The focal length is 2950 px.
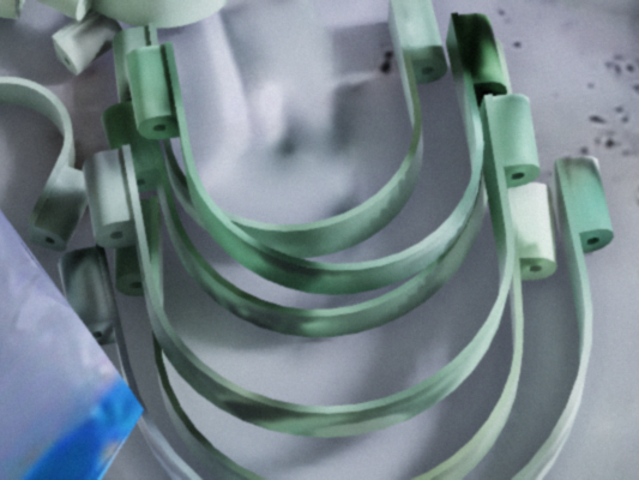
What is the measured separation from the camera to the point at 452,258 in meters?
1.199

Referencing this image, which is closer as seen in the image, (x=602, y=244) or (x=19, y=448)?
(x=19, y=448)

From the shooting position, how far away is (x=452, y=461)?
1150 millimetres

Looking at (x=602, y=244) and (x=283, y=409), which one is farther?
(x=602, y=244)

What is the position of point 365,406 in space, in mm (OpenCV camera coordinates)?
(18, 64, 1136)

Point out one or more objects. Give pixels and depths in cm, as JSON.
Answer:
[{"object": "large green clip", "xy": [161, 121], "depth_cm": 119.7}]

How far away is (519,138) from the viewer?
3.899 feet

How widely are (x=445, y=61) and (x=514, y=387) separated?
14.9 centimetres

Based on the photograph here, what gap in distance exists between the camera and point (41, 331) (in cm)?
114.2

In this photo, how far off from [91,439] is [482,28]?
242mm

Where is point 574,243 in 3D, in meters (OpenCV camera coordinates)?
(0.103, 0.001, 1.191)

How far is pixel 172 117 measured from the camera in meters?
1.195

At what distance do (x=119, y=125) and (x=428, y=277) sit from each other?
14.5 centimetres

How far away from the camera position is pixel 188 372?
3.794 feet

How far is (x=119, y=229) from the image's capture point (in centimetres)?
117.8

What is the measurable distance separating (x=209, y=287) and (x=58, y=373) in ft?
0.312

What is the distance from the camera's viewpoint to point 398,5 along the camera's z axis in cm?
124.0

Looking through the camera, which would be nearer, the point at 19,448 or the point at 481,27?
the point at 19,448
